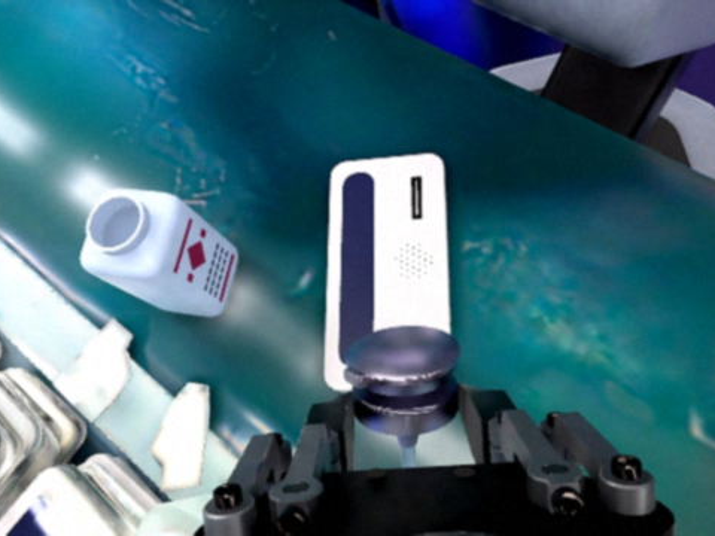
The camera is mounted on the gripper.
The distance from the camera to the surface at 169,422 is 386 mm.
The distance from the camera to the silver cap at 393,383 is 202 mm.
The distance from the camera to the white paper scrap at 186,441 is 379 mm.
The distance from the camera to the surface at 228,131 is 465 mm.
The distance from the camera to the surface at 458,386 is 222 mm.
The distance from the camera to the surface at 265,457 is 139 mm.
